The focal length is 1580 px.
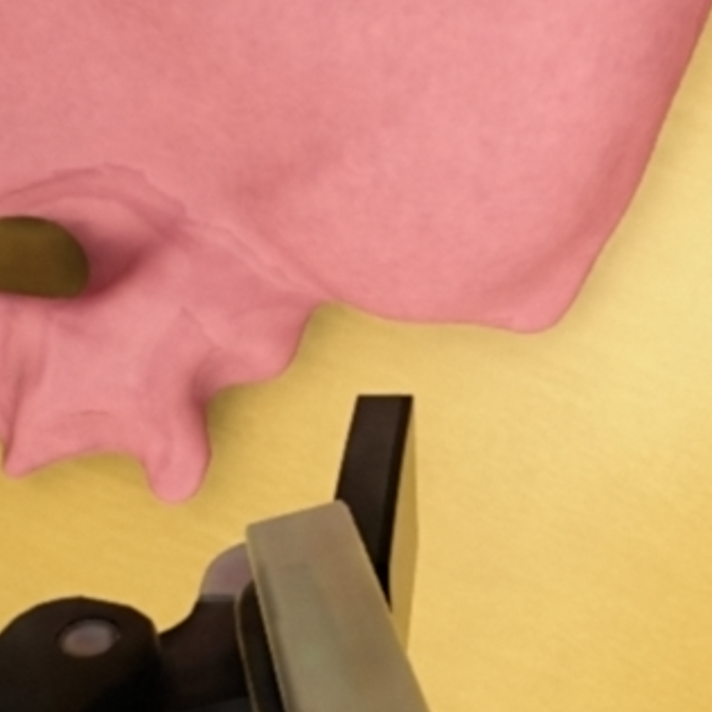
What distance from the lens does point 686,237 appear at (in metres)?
0.37

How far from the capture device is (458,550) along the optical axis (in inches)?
16.31

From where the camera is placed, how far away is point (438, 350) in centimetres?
38.8

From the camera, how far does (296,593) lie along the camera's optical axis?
0.13 metres

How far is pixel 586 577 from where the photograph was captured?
0.41m

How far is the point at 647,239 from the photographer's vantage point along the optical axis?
0.37 metres

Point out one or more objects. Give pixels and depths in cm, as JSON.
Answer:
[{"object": "pink cloth", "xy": [510, 1], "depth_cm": 28.3}]

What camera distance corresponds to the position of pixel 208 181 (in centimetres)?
33.6

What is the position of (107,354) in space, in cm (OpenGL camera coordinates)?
(-5.4, 0.0, -35.4)

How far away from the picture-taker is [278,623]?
5.11 inches

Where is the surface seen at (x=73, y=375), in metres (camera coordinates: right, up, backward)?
(-0.062, -0.004, -0.358)
